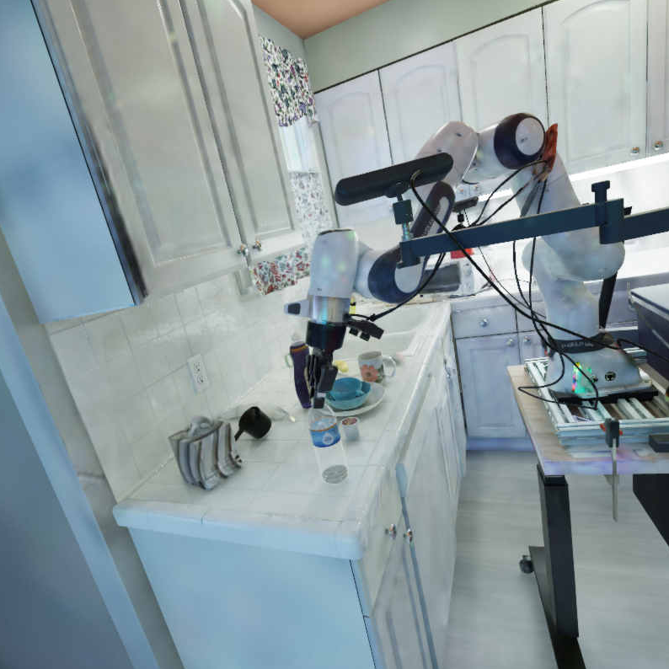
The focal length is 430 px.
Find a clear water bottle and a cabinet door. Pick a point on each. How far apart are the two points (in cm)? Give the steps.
Clear water bottle: at (330, 460), depth ≈ 90.1 cm
Cabinet door: at (181, 239), depth ≈ 89.0 cm
Gap in the image plane ≈ 55.6 cm
Depth gap = 90.1 - 89.0 = 1.1 cm
Total distance = √(gap in the image plane² + depth gap²) = √(55.6² + 1.1²) = 55.6 cm
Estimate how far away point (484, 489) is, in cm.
218.4
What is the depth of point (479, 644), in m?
1.449
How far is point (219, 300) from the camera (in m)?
1.511
